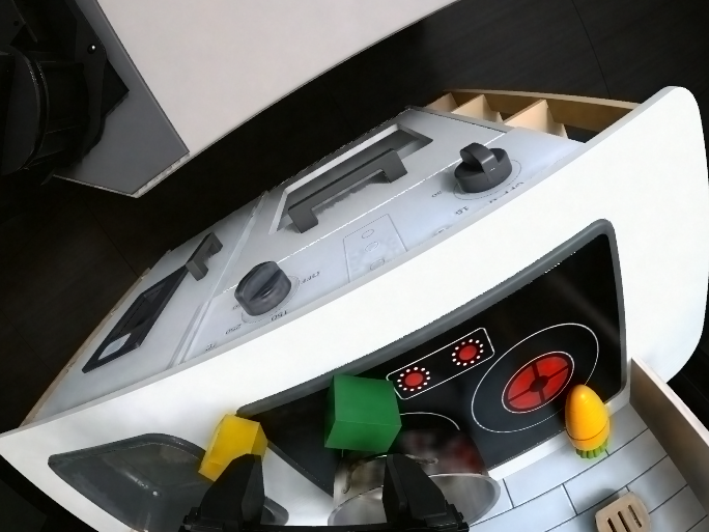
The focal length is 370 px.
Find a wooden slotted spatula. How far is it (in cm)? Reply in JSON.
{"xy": [611, 511], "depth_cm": 15.5}
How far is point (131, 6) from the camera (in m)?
0.26
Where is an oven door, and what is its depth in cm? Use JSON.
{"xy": [332, 205], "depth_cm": 39.0}
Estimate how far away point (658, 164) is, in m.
0.17
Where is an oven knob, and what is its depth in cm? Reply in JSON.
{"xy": [254, 289], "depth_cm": 25.8}
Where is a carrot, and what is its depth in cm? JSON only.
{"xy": [580, 406], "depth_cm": 19.7}
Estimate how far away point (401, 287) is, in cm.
19.4
